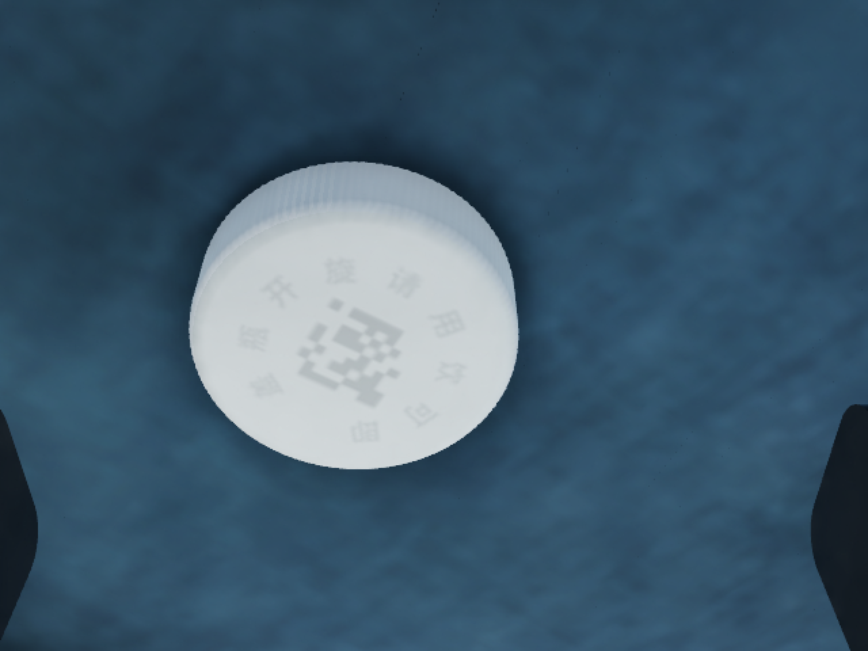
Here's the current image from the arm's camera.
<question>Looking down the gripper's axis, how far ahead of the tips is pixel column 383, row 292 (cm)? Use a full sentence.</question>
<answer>The remaining forward travel before the fingers are even with pixel column 383, row 292 is 1.2 cm.</answer>
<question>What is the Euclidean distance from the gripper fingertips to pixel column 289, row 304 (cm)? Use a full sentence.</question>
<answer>The distance separating pixel column 289, row 304 from the fingertips is 2.2 cm.</answer>
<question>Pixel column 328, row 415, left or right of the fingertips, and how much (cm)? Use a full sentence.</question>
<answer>The side-to-side move that centers the gripper on pixel column 328, row 415 is 1.2 cm left.</answer>
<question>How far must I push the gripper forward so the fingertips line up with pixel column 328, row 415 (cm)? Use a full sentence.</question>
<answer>The remaining forward travel before the fingers are even with pixel column 328, row 415 is 1.2 cm.</answer>
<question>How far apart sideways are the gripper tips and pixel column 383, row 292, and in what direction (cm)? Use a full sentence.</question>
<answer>Measured left/right from the fingertips, pixel column 383, row 292 sits 0.5 cm left.</answer>
